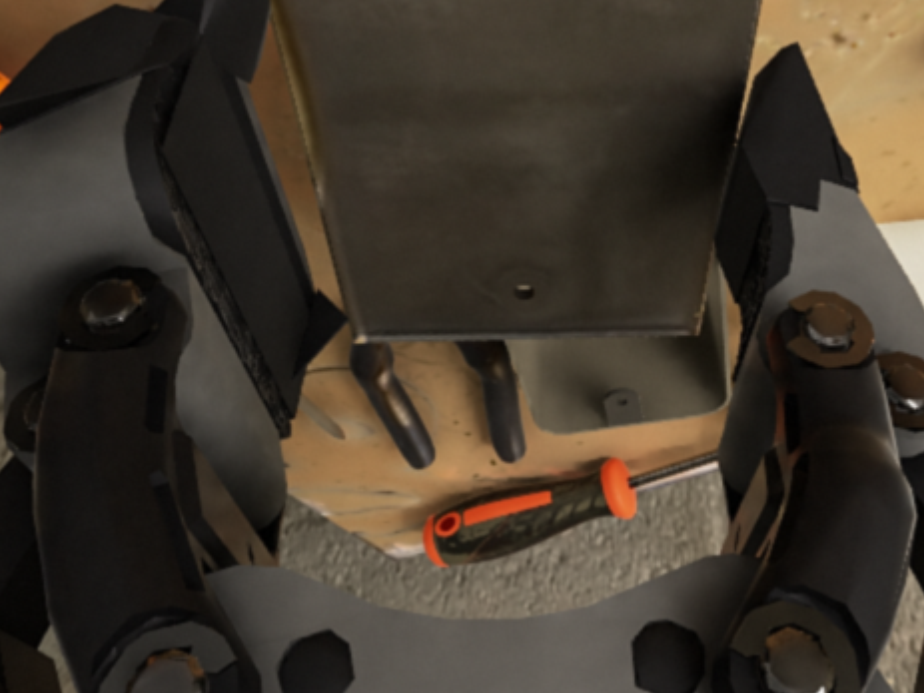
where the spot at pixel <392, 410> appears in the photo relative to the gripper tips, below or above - Below.
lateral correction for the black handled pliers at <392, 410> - Left: 5.1 cm.
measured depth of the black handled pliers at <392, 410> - 30.2 cm.
